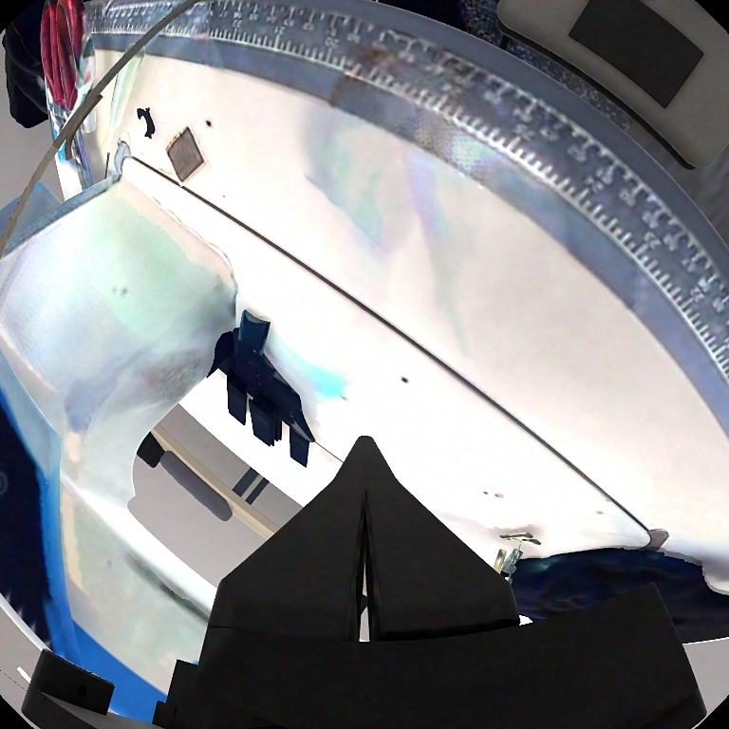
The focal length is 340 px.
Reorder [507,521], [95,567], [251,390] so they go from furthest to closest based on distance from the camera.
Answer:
1. [251,390]
2. [507,521]
3. [95,567]

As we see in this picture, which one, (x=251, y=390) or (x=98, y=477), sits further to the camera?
(x=251, y=390)

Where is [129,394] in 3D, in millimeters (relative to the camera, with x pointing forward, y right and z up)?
(167, -139, -18)

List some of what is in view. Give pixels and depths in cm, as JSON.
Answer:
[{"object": "dark navy strip", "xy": [250, 373], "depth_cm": 26.6}]

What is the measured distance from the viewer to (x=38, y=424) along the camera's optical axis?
105mm

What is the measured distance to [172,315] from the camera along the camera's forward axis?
0.174m

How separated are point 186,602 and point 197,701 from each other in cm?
8.1

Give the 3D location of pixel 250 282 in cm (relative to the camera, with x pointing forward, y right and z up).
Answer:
(19.8, -7.1, 5.1)

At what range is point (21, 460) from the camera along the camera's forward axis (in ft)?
0.308

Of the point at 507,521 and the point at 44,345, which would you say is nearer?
the point at 44,345

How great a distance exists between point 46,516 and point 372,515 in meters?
0.147

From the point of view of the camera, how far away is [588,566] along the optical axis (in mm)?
204

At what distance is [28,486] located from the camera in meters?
0.091

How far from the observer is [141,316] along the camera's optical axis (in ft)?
0.530

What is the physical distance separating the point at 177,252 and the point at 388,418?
0.568ft

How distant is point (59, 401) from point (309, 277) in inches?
5.94

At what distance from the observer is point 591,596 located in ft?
0.724

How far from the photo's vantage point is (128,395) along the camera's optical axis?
0.546ft
